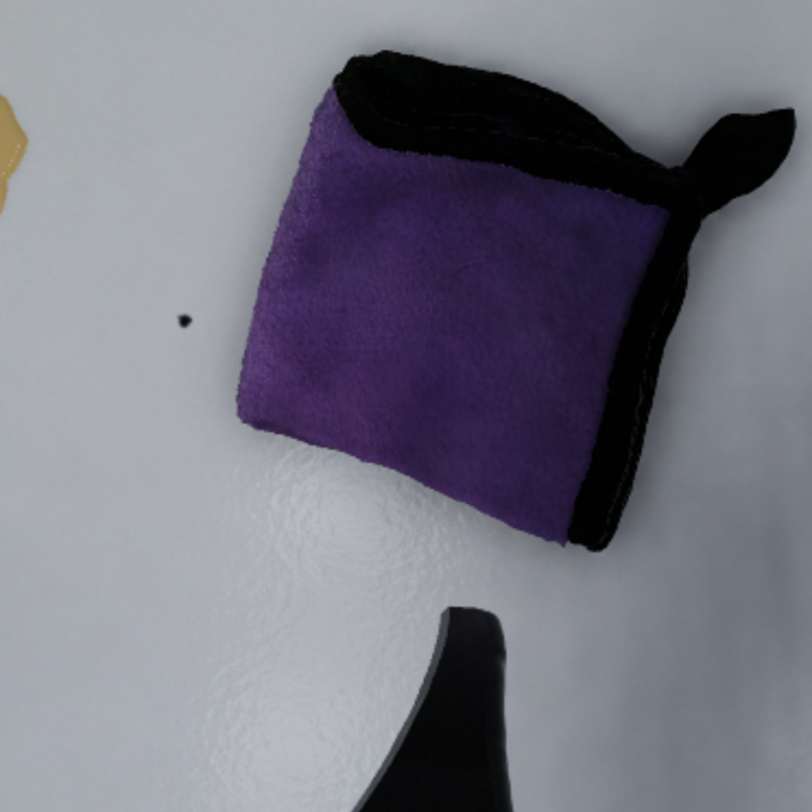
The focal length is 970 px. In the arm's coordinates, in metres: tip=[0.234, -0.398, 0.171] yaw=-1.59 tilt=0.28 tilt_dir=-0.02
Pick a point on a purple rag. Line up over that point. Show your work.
Purple rag: at (459, 263)
Spot straight below the gripper: (568, 472)
Gap right in the picture ≈ -0.029 m
Gap up in the picture ≈ 0.056 m
Picture right, in the arm's axes = (cos(yaw), sin(yaw)) = (cos(-1.59), sin(-1.59)) = (-0.019, -1.000)
Picture up, in the arm's axes = (-sin(yaw), cos(yaw)) = (1.000, -0.019)
Move = gap right × picture right + gap up × picture up = -0.029 × (-0.019, -1.000) + 0.056 × (1.000, -0.019) = (0.057, 0.028) m
Target = tip + move = (0.234, -0.398) + (0.057, 0.028) = (0.291, -0.370) m
Length of the move = √(0.057² + 0.028²) = 0.064 m
Lined up before moving (within 0.02 m)? 0.064 ≥ 0.02, so no
